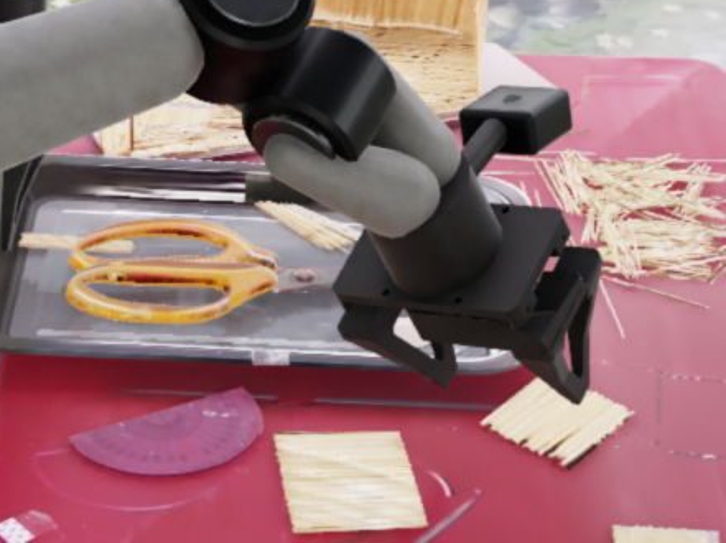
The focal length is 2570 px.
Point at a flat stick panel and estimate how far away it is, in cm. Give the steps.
Position in the image: (379, 491)
Edge pixels: (283, 483), (414, 477)
Span in the image = √((414 - 283)² + (483 - 477)²) = 131 px
Real span ≈ 6.6 cm
Distance from the camera = focal length × real span / span in the image = 2570 × 6.6 / 131 = 129.5 cm
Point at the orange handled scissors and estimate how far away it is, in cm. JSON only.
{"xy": [81, 297], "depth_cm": 140.1}
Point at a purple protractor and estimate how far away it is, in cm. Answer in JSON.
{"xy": [218, 431], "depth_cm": 132.2}
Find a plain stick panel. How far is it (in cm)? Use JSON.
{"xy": [596, 418], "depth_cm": 133.4}
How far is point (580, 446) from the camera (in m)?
1.313
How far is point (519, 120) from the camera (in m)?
1.241
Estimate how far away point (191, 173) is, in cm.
152.7
